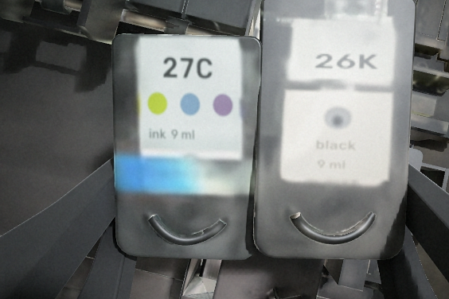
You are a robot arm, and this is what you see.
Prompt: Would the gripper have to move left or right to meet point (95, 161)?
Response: Left

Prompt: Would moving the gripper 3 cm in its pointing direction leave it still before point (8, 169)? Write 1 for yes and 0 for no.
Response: 1

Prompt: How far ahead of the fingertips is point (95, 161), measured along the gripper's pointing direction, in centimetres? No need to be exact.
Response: 5 cm

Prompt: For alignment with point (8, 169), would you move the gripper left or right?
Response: Left

